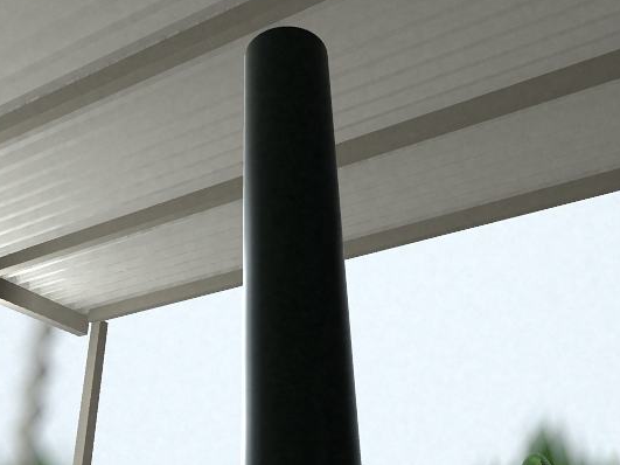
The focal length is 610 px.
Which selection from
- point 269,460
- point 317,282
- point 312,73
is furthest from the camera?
point 312,73

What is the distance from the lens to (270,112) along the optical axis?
26.6 cm

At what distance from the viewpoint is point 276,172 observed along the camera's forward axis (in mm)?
250

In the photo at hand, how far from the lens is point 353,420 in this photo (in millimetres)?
211

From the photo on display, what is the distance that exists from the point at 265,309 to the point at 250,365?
2.1 cm

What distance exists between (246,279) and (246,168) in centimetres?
5.3

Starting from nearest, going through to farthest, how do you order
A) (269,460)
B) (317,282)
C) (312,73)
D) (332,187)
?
1. (269,460)
2. (317,282)
3. (332,187)
4. (312,73)

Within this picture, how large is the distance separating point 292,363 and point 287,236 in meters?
0.050

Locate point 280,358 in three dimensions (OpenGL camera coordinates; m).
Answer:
(-0.010, -0.044, -0.211)

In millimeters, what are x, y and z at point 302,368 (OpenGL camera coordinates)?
(-2, -47, -208)

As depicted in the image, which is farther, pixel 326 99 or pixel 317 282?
pixel 326 99

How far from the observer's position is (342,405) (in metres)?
0.208

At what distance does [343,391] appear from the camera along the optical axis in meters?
0.212

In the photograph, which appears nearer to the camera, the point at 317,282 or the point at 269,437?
the point at 269,437

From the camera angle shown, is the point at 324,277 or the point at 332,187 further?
the point at 332,187

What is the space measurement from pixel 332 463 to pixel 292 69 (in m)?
0.169

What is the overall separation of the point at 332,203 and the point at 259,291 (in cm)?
5.0

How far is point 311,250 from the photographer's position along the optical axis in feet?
0.762

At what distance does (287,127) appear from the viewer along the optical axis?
0.260 m

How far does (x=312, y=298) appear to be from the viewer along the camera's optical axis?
222mm

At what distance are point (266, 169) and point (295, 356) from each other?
0.082 metres

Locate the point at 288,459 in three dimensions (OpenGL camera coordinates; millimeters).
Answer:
(-7, -73, -194)

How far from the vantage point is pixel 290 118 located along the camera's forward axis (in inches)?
10.34
